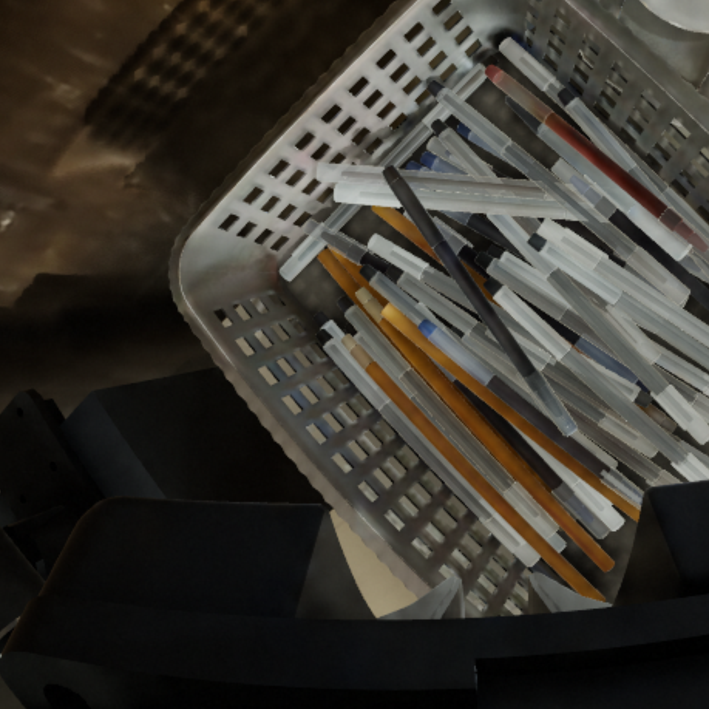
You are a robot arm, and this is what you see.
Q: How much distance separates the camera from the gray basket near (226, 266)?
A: roughly 13.5 in
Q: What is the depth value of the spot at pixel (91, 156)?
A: roughly 15.9 in
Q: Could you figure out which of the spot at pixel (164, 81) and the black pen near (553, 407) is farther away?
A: the spot at pixel (164, 81)
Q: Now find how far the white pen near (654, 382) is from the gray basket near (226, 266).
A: roughly 7.9 in
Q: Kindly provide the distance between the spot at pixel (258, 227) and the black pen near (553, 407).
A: roughly 6.1 in
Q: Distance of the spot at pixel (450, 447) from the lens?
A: roughly 13.5 in
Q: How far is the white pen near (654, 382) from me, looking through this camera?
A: roughly 11.9 in
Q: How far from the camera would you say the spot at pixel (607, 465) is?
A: roughly 12.7 in
